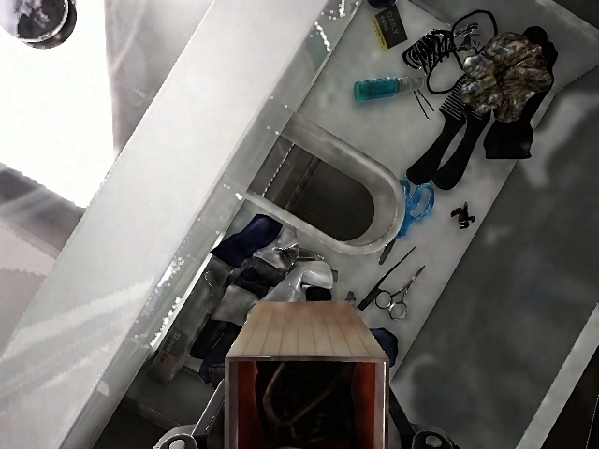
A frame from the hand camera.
**Question:** Going 36cm along the direction the fingers point: short of the dark cloth at (267, 229) still?
**Answer:** nope

**Question:** Would the tool's pointing direction hit within 4cm of the dark cloth at (267, 229)?
**Answer:** nope

